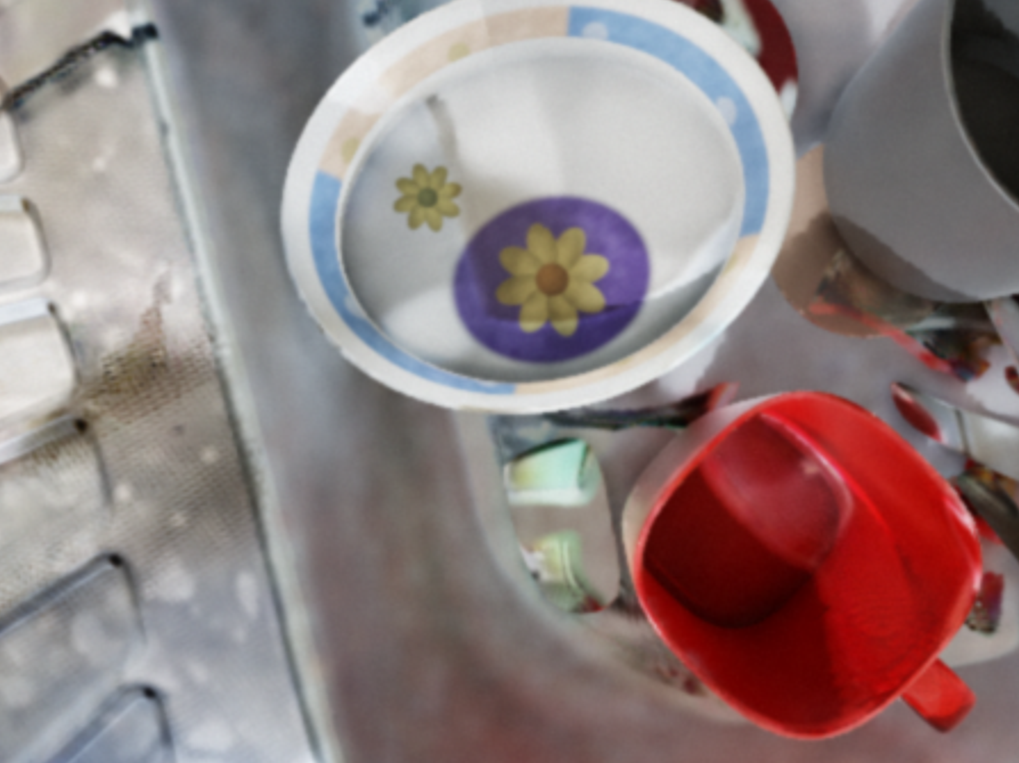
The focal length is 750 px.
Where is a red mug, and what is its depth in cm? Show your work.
Pixel: (830, 618)
Edge pixels: (631, 574), (982, 555)
Size in pixels = √((982 − 631)² + (574 − 555)²) = 352 px
True size ≈ 11.5 cm
Depth = focal length × true size / size in pixels = 750 × 11.5 / 352 = 24.5 cm
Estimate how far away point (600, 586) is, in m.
0.301
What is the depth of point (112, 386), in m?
0.164
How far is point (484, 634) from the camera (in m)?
0.291
